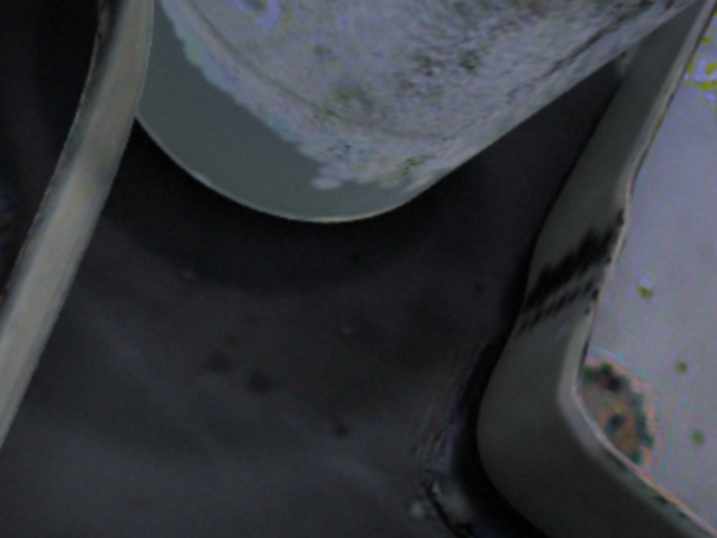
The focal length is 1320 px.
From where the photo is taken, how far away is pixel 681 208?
28.5 centimetres

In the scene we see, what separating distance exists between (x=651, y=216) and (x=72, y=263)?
0.138m

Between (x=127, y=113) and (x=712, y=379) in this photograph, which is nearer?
(x=127, y=113)

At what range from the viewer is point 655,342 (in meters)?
0.269

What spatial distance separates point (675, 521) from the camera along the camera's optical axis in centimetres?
22.6

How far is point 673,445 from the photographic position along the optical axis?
0.856 feet

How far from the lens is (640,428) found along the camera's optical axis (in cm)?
25.9

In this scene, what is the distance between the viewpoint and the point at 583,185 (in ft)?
0.893

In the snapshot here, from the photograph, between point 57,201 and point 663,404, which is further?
point 663,404

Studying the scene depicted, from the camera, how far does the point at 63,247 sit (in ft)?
0.625

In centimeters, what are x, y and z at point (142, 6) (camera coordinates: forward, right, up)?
(20.1, -3.3, 4.0)

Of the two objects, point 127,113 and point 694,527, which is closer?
point 127,113

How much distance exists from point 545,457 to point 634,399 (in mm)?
34

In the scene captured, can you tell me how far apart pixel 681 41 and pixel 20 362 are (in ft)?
0.524

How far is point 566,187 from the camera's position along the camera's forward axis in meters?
0.286

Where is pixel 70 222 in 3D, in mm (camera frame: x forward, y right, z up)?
(192, -42, 7)

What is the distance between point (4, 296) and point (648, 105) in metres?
0.139
